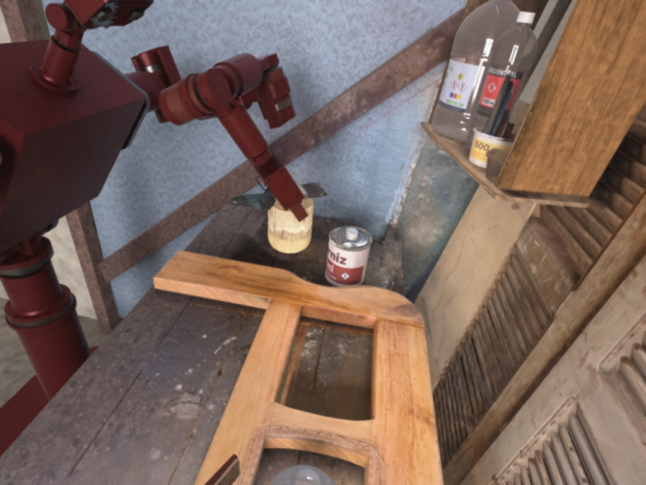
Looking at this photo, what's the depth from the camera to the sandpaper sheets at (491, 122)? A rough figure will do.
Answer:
roughly 76 cm
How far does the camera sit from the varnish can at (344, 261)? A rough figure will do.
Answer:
roughly 95 cm
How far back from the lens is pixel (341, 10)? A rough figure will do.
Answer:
roughly 102 cm
